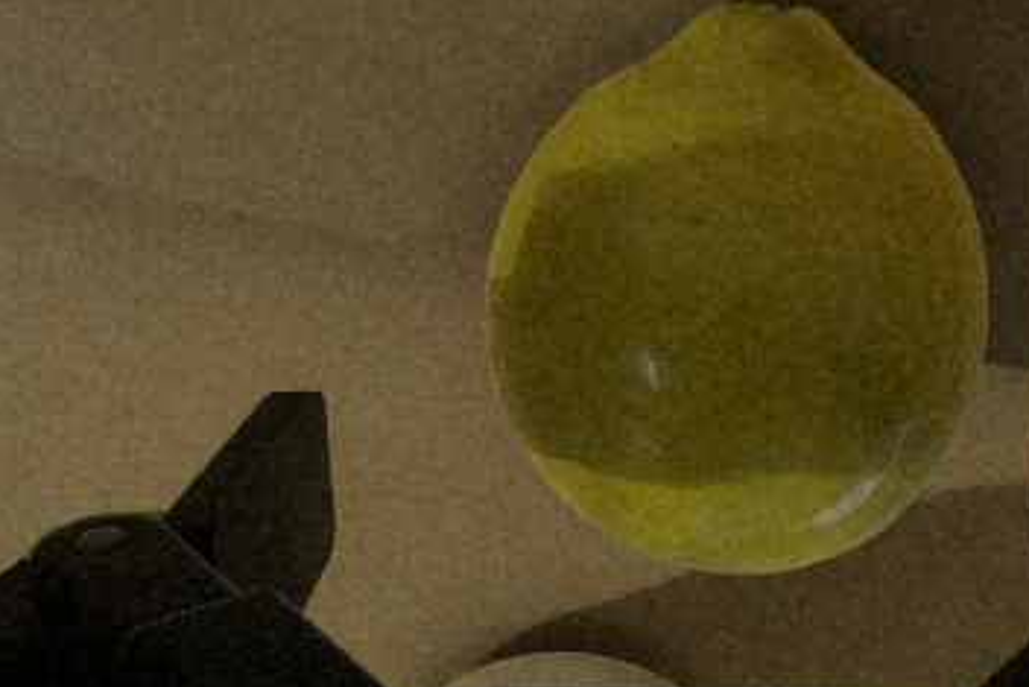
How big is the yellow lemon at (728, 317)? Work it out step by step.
True span ≈ 6.6 cm
Opposite edges: (555, 491), (926, 120)
Span in the image = √((926 − 555)² + (491 − 120)²) = 525 px
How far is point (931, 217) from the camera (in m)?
0.162
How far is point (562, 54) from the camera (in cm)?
20.5
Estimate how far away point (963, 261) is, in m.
0.166
